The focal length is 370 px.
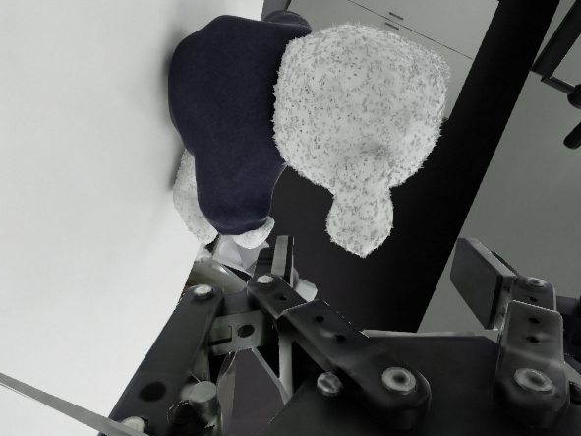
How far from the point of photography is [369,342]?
0.08 m

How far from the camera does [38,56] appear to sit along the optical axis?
168 millimetres

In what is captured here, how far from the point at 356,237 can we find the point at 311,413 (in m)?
0.13

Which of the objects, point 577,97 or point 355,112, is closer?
point 355,112

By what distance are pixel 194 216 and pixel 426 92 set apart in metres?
0.24

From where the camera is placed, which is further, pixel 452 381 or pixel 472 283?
pixel 472 283

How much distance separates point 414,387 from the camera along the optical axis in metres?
0.07

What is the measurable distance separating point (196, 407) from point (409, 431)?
41 millimetres

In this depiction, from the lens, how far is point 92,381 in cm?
40.4

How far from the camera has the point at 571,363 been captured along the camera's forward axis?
0.11 m

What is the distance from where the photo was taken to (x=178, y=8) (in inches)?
10.29

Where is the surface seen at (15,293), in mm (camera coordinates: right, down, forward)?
(-158, 44, 218)

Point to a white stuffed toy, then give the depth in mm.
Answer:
(229, 77), 242 mm

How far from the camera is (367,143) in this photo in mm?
194

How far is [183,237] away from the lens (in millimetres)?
515

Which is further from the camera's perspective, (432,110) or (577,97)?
(577,97)

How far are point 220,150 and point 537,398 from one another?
22.5cm

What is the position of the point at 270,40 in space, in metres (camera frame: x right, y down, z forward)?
(-0.012, -0.115, 0.246)
